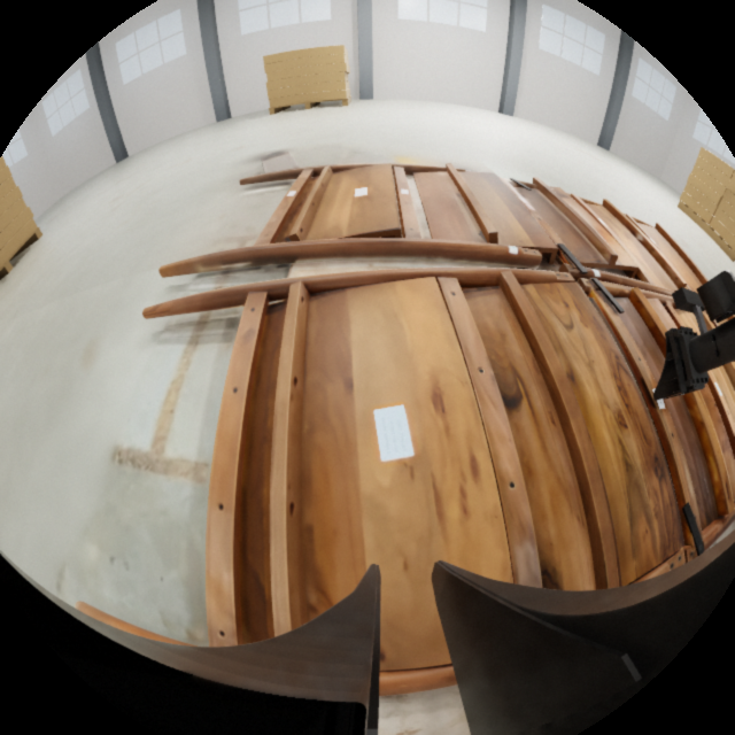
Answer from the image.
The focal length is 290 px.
measured distance pixel [567, 233] to the brown wooden board @ [472, 215] (cm)	31
larger camera distance pixel [556, 502] or the brown wooden board @ [472, 215]	brown wooden board @ [472, 215]
true distance pixel [558, 215] to pixel [110, 395] (cm)	127
pixel [219, 325] range from camera (cm)	50
measured depth of pixel [558, 215] (cm)	70
pixel [567, 233] or pixel [110, 395] in front	pixel [110, 395]
pixel [185, 604] distance from lens (cm)	24
